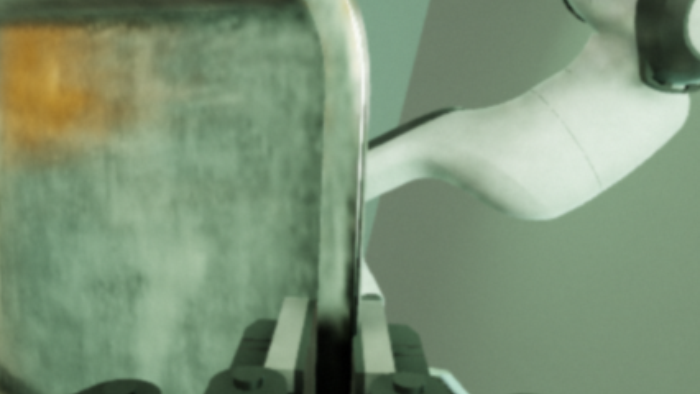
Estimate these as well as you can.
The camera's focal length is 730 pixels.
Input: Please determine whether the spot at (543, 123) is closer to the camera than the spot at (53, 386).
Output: No
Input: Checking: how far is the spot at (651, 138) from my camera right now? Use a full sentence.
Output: The z-distance from the camera to the spot at (651, 138) is 60.7 centimetres.
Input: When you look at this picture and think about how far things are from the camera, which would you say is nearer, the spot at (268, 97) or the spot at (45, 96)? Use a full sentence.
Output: When the spot at (268, 97) and the spot at (45, 96) are compared by distance to the camera, the closer is the spot at (268, 97).
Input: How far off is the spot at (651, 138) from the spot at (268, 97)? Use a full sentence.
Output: Going straight from the spot at (268, 97) to the spot at (651, 138) covers 51.4 centimetres.
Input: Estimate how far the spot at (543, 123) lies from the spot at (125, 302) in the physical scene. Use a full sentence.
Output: The direct distance between the spot at (125, 302) and the spot at (543, 123) works out to 45.3 centimetres.
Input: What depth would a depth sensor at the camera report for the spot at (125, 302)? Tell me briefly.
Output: The scene depth at the spot at (125, 302) is 22.7 centimetres.
